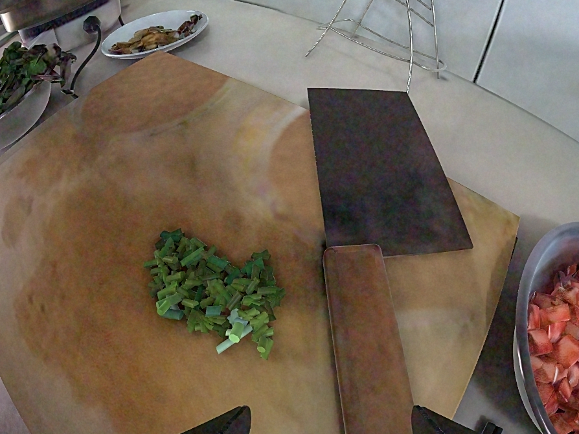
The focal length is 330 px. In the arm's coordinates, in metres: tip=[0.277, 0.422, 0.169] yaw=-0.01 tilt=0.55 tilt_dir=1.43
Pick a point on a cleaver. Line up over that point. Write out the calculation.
Cleaver: pixel (412, 209)
Where the gripper would land: (316, 422)
Error right in the picture ~ 0.061 m
Error up in the picture ~ 0.130 m
Picture right, in the arm's axes = (cos(yaw), sin(yaw)) = (cos(-0.01), sin(-0.01)) = (1.000, -0.010)
Picture up, in the arm's axes = (-sin(yaw), cos(yaw)) = (0.010, 1.000)
Move = error right * picture right + error up * picture up = 0.061 * (1.000, -0.010) + 0.130 * (0.010, 1.000) = (0.062, 0.129) m
Target = tip + move = (0.277, 0.422) + (0.062, 0.129) = (0.339, 0.551) m
Length of the move = sqrt(0.062**2 + 0.129**2) = 0.143 m
Lined up to begin with (within 0.02 m)? 0.143 >= 0.02, so no
